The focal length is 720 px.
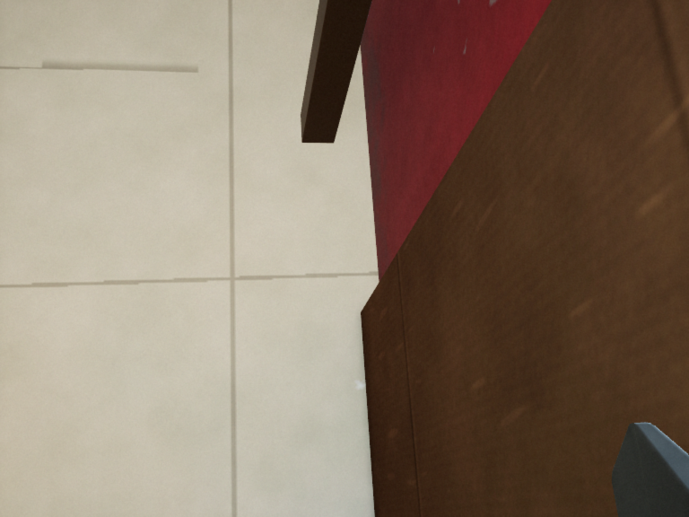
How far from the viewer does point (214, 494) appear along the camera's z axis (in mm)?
825

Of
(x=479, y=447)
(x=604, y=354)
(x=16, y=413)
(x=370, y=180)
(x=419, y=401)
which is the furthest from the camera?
(x=370, y=180)

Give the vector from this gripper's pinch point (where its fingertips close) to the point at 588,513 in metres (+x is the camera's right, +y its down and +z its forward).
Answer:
(0.120, 0.089, 0.223)

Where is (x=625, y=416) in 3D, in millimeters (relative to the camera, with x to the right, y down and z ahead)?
(118, 66, 302)

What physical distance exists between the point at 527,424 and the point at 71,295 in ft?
2.118

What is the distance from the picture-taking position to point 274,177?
38.23 inches

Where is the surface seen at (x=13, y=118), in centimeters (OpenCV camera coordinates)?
(-43.5, -18.4, 94.6)

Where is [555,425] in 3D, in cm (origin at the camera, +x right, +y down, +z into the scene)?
(10.8, 8.5, 36.8)

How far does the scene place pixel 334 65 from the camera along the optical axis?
0.826 m

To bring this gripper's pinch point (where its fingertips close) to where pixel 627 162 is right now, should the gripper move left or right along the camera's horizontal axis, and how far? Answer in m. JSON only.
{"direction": "right", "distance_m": 0.124}

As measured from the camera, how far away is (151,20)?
40.41 inches

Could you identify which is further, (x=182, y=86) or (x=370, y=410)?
(x=182, y=86)

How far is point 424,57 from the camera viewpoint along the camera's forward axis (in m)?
0.711

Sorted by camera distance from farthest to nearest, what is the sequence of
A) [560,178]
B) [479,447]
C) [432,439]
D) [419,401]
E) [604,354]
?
[419,401] → [432,439] → [479,447] → [560,178] → [604,354]

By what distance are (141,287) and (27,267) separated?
0.139 meters

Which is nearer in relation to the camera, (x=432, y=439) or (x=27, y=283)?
(x=432, y=439)

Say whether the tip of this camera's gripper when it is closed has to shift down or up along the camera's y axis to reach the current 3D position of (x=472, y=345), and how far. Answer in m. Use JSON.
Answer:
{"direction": "down", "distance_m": 0.030}

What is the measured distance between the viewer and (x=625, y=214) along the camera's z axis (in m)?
0.301

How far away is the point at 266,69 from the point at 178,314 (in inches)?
14.82

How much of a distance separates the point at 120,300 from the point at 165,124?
0.251 metres

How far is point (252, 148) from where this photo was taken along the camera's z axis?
98.1 cm

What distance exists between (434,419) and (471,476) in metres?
0.093

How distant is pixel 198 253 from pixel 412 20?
39.0cm

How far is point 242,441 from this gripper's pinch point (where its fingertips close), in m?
0.768

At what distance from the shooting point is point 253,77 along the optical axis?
1019 mm

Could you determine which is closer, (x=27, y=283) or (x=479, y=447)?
(x=479, y=447)

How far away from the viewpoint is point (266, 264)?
0.928 metres
